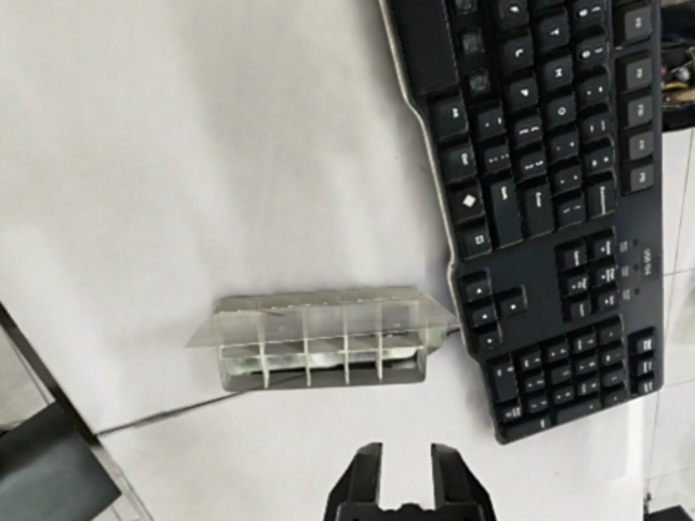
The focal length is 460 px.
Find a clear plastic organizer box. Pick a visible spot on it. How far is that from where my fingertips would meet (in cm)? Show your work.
Where the fingertips would meet: at (403, 449), depth ≈ 19.4 cm
Clear plastic organizer box: at (334, 330), depth ≈ 21.1 cm
Forward = object depth - fingertip depth = 21.1 - 19.4 = 1.7 cm
Right of the fingertips ≈ -3.2 cm
Down from the fingertips ≈ -4.7 cm
Total distance = √(forward² + right² + down²) = √(1.7² + (-3.2)² + (-4.7)²) = 5.9 cm
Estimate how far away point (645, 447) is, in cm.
146.8
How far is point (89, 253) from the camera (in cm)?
24.9
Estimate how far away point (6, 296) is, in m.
0.25
